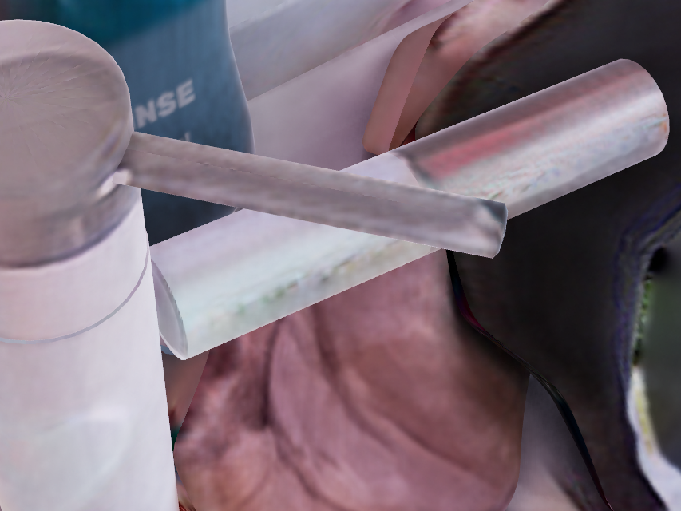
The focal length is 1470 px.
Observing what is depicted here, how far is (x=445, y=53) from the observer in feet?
1.768

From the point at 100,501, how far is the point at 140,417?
2.8 centimetres

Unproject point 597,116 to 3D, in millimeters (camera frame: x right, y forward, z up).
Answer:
(67, 381, 36)

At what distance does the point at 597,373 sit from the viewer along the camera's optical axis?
1.547 feet

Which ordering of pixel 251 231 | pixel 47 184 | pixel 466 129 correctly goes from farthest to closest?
pixel 466 129 → pixel 251 231 → pixel 47 184

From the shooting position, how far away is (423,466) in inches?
18.05

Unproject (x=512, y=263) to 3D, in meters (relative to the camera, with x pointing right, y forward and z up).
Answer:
(0.055, 0.470, -0.003)

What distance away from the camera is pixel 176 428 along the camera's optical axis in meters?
0.404

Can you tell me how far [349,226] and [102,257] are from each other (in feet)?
0.168

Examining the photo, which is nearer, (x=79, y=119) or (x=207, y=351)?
(x=79, y=119)

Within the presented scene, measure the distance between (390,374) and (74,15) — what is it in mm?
151

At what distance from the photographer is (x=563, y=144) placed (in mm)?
376

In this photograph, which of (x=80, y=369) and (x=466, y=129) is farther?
(x=466, y=129)

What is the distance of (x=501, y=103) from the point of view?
470 mm

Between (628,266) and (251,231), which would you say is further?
(628,266)

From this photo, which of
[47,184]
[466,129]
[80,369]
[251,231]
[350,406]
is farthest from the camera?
[350,406]

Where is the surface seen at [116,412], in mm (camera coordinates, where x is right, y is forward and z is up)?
(-50, 326, -35)

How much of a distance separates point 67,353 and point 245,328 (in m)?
0.059

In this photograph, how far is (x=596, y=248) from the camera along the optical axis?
473 millimetres

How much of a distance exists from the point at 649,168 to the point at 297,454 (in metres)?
0.148

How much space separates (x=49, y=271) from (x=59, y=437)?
0.059 metres

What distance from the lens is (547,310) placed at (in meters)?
0.468

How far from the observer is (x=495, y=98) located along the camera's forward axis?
1.544ft
